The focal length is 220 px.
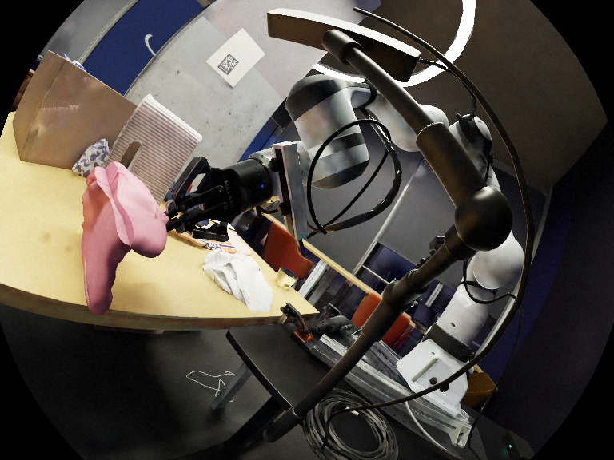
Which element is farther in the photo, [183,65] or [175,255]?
[183,65]

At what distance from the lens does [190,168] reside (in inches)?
9.69

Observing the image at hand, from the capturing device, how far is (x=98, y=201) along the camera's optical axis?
195 mm

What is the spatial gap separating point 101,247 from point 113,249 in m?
0.033

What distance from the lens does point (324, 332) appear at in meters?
0.525

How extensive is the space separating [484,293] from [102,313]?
0.706 meters

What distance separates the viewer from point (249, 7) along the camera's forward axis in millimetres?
710

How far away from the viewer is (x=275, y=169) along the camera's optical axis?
26.4 centimetres

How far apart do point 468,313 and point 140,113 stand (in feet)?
2.611

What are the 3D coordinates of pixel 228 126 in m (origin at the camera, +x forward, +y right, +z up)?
(1.070, -0.433, 0.569)

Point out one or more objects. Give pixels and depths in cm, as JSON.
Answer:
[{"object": "white cloth", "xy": [237, 273], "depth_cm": 52.8}, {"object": "large plastic box", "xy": [161, 162], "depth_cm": 37.2}, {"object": "cardboard box", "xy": [109, 112], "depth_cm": 39.1}, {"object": "pink cloth", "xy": [105, 239], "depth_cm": 15.7}]

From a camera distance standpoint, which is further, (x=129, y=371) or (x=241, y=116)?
(x=241, y=116)

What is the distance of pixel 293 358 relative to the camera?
381 mm

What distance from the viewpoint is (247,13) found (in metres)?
0.730

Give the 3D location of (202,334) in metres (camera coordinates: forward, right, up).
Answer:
(1.215, -0.678, -0.678)

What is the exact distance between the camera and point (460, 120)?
0.395 metres

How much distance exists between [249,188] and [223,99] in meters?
0.985

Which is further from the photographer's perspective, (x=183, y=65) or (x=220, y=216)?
(x=183, y=65)
